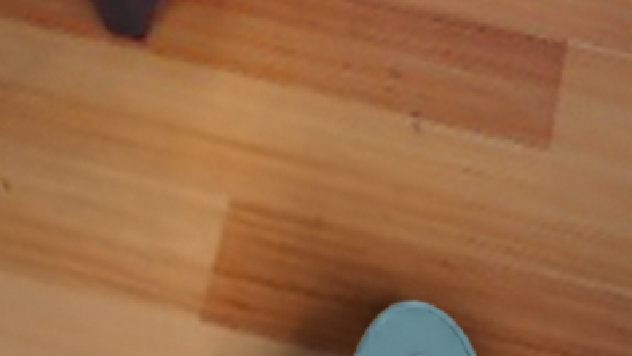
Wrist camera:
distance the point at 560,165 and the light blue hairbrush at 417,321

~5.8 centimetres

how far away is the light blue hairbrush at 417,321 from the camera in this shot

~15.6 centimetres

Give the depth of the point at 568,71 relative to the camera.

~18.8 centimetres

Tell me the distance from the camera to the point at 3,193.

~16.9 centimetres

